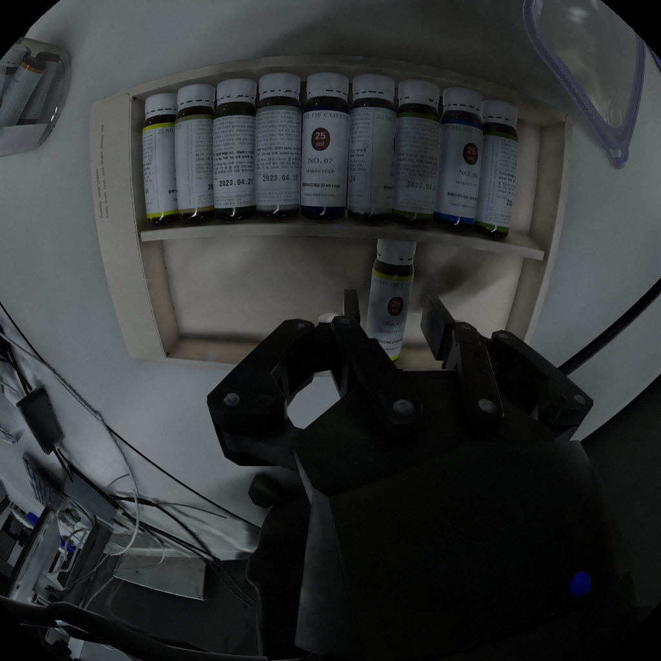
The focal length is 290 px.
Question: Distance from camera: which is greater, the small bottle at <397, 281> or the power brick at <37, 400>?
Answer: power brick

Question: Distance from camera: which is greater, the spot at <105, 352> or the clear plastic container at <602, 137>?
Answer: spot at <105, 352>

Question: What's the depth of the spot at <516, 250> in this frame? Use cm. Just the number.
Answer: 14

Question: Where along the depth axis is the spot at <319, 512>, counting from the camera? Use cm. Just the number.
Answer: 5

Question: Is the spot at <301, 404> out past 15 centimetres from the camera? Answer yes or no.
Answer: Yes

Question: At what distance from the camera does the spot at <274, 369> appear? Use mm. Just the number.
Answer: 95

